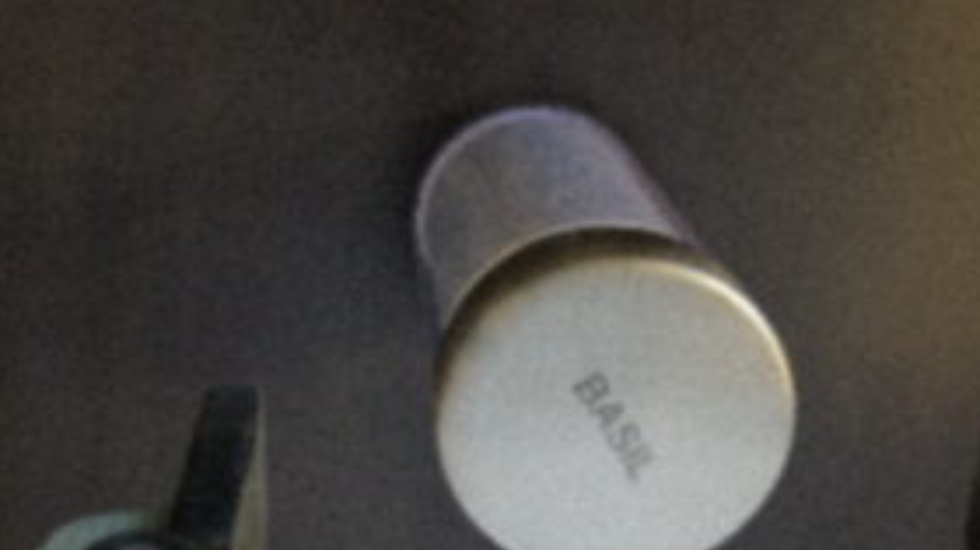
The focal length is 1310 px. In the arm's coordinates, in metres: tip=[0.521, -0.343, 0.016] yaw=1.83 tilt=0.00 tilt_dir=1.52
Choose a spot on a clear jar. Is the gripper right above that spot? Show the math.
Clear jar: at (526, 152)
Going straight down, the gripper lands at: (526, 229)
Gap right in the picture ≈ -0.005 m
Gap up in the picture ≈ 0.022 m
Picture right, in the arm's axes = (cos(yaw), sin(yaw)) = (cos(1.83), sin(1.83)) = (-0.256, 0.967)
Picture up, in the arm's axes = (-sin(yaw), cos(yaw)) = (-0.967, -0.256)
Move = gap right × picture right + gap up × picture up = -0.005 × (-0.256, 0.967) + 0.022 × (-0.967, -0.256) = (-0.020, -0.010) m
Target = tip + move = (0.521, -0.343) + (-0.020, -0.010) = (0.501, -0.353) m
Distance to move = √((-0.020)² + (-0.010)²) = 0.022 m
Lined up (within 0.02 m)? 0.022 ≥ 0.02, so no
